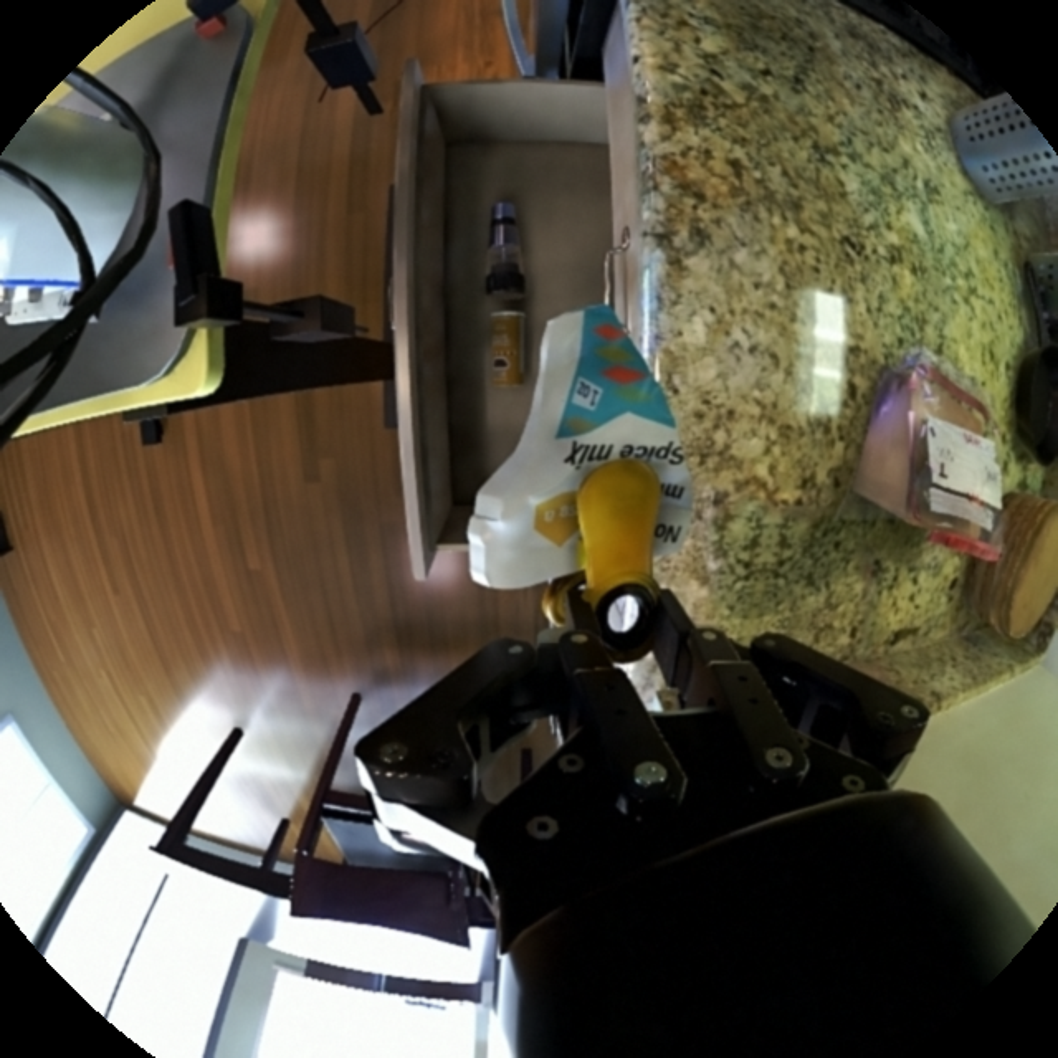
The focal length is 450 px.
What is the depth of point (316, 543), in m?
1.281
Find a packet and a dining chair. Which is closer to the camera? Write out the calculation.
Packet: pixel (554, 491), depth ≈ 14.0 cm
Dining chair: pixel (422, 903), depth ≈ 75.9 cm
Comparison: 14.0 < 75.9
Closer: packet
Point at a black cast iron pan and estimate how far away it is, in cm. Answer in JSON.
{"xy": [1027, 443], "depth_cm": 28.1}
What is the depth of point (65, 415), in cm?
22.9
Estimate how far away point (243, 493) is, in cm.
121.5
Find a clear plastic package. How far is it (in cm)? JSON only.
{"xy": [915, 420], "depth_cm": 23.2}
